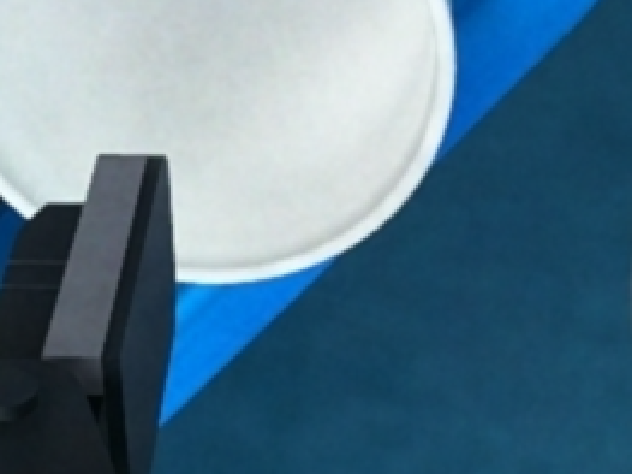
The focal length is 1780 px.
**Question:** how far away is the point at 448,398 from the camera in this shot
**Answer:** In camera coordinates, the point at 448,398 has a depth of 44.6 centimetres.

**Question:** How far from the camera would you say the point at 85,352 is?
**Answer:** The range from the camera to the point at 85,352 is 15.1 centimetres.

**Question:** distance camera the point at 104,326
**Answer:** The estimated depth of the point at 104,326 from the camera is 15.5 centimetres.

